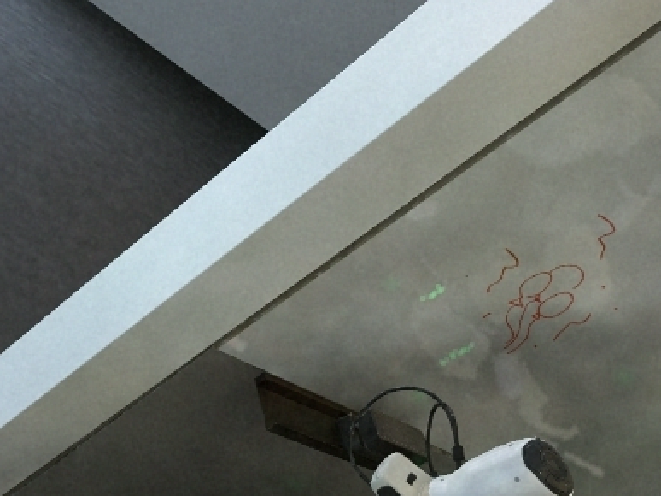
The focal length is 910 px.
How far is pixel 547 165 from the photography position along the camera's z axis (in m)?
0.959

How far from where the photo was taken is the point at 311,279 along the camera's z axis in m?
1.024

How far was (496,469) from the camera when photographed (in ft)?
2.983

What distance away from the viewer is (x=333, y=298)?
105.5 centimetres

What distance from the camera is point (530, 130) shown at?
0.916 meters

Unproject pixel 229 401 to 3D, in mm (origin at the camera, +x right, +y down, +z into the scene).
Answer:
(-130, 199, 1174)

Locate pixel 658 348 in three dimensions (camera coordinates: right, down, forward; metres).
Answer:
(0.481, 0.146, 1.306)

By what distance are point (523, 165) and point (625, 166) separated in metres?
0.125

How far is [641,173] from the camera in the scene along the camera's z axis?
3.284 feet

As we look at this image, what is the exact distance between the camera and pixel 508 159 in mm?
940

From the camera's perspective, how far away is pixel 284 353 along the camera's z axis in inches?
43.97

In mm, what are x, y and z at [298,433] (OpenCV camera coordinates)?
(-39, 230, 1116)

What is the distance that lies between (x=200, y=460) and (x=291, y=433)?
222 mm

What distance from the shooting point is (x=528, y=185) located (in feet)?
3.205
